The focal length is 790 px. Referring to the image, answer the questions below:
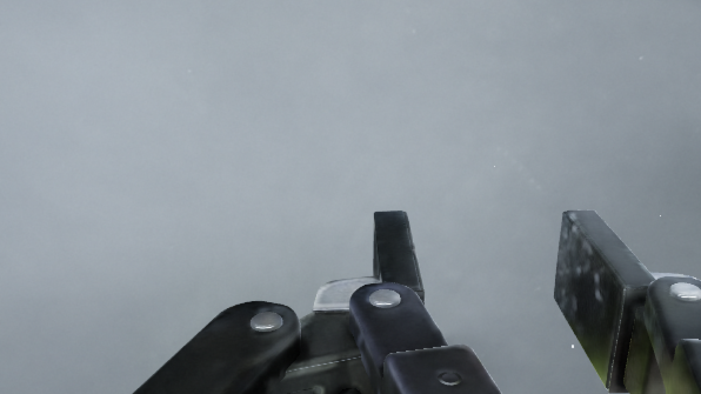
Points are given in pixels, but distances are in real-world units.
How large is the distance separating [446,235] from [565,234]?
0.602 ft

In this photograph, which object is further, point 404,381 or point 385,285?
point 385,285

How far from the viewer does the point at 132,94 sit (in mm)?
345

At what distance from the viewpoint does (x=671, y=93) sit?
0.338m

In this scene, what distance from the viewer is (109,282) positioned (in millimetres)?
355

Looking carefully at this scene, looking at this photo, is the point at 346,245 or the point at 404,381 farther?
the point at 346,245

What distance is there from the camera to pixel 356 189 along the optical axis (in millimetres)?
347

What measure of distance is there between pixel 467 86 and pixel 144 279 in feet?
0.544

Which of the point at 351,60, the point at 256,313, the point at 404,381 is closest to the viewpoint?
the point at 404,381

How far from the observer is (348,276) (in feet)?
1.153

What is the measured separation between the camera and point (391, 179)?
34.6cm

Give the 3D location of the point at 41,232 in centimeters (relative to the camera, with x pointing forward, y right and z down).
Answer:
(35.4, -13.7, 1.6)

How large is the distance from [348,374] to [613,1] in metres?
0.266

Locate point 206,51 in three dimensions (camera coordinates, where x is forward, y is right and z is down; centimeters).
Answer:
(34.2, -6.2, -6.3)

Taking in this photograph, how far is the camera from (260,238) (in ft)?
1.151

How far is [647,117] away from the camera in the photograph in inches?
13.36

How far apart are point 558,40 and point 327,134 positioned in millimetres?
106

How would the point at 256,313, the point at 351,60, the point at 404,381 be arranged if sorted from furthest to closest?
the point at 351,60 > the point at 256,313 > the point at 404,381

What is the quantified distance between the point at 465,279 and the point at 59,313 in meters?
0.182

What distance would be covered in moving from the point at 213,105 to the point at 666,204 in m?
0.201

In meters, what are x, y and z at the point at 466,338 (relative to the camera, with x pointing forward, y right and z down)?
(0.353, 0.052, 0.063)

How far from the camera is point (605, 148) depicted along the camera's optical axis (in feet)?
1.120

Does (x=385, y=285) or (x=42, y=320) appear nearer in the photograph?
(x=385, y=285)
